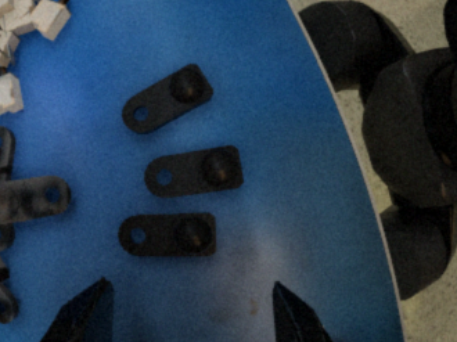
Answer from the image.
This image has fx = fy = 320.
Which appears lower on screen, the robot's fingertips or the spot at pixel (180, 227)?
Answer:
The robot's fingertips.
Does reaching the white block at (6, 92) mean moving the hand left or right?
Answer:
left
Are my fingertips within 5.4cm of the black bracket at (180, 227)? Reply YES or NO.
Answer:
YES.
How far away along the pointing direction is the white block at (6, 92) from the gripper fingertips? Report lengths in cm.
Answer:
6.3
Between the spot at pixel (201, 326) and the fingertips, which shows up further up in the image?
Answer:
The fingertips.
